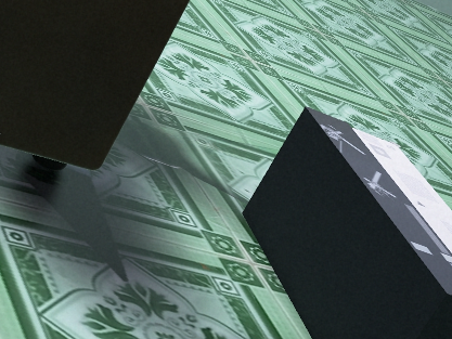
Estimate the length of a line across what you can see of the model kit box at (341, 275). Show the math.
Actual size ≈ 13.5 cm
Edges: (297, 311), (420, 213)
Apparent size = √((420 - 297)² + (311 - 213)²) = 157 px
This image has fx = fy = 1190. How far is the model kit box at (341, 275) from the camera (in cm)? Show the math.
Depth = focal length · actual size / apparent size = 1190 · 13.5 / 157 = 102.3 cm
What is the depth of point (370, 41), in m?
2.231
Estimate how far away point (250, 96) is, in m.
1.538
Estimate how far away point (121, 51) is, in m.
0.596
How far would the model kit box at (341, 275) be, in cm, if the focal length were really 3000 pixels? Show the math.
Depth = focal length · actual size / apparent size = 3000 · 13.5 / 157 = 258.0 cm
